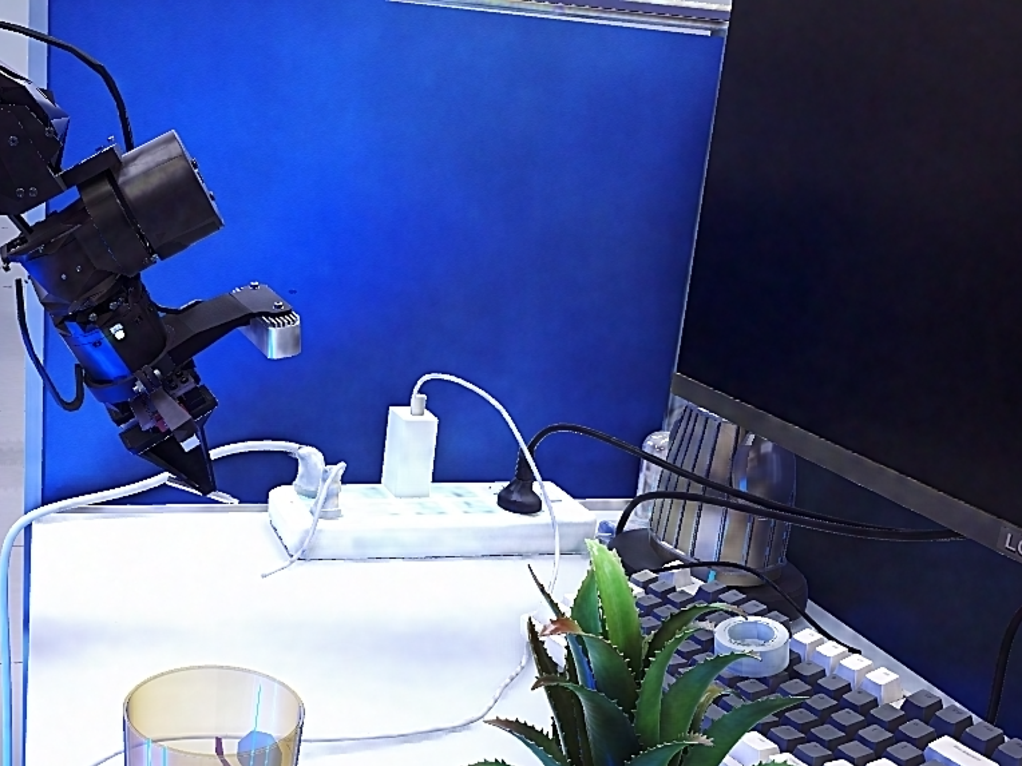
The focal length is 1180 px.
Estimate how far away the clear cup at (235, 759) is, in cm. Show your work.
Real size ≈ 7.5 cm
Opposite edges: (124, 759), (297, 759)
Size in the image = 297 − 124 = 173 px
Depth = focal length × real size ÷ size in the image = 1180 × 7.5 ÷ 173 = 51.2 cm
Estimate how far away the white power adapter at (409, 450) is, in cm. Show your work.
Real size ≈ 7.1 cm
Opposite edges: (404, 498), (413, 415)
Size in the image = √((413 − 404)² + (498 − 415)²) = 83 px
Depth = focal length × real size ÷ size in the image = 1180 × 7.1 ÷ 83 = 100.9 cm
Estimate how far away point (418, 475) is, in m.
0.993
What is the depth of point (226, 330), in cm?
71.6
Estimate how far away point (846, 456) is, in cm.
67.3
